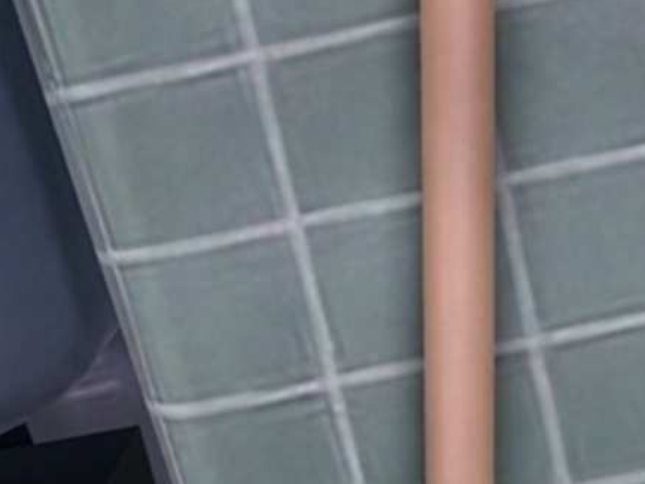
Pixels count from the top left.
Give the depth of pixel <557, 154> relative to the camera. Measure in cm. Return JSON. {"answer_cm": 32}
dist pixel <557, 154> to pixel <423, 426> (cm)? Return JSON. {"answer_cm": 7}
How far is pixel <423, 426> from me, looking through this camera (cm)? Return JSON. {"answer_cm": 34}
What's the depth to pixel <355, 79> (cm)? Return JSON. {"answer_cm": 32}
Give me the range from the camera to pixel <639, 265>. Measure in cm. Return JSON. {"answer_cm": 33}
